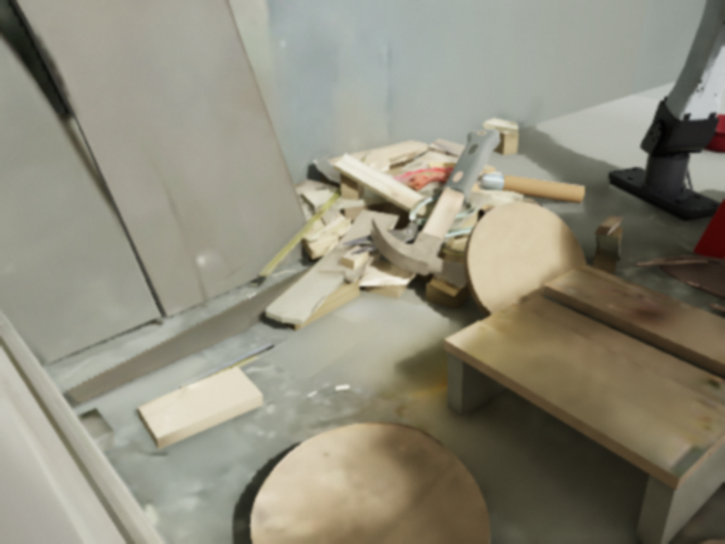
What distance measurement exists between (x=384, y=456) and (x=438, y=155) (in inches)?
30.78

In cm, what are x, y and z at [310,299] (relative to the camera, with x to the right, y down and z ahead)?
(-6.2, 3.3, 74.4)

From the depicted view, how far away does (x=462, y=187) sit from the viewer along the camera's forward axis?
33.76 inches

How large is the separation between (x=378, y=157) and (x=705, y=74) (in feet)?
1.699

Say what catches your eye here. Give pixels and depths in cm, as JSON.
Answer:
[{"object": "wooden crate", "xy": [606, 332], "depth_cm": 58.9}, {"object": "wood offcut", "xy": [322, 284], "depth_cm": 77.2}, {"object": "hammer", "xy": [442, 216], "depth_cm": 81.6}]

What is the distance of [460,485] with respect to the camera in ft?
1.589

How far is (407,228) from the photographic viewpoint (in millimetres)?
837

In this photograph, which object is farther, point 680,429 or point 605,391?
point 605,391

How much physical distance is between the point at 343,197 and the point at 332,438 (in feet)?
1.583

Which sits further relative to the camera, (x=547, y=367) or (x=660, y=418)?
(x=547, y=367)

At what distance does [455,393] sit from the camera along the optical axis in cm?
59.3

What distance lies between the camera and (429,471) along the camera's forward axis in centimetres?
49.6

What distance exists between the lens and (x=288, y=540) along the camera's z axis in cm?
44.1

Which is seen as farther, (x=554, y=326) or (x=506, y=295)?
(x=506, y=295)

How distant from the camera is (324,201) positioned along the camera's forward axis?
3.063 feet

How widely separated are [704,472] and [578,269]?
0.262 m

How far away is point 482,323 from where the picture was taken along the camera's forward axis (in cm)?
59.3

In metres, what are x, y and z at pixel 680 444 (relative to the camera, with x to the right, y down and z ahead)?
(0.228, 0.124, 0.449)
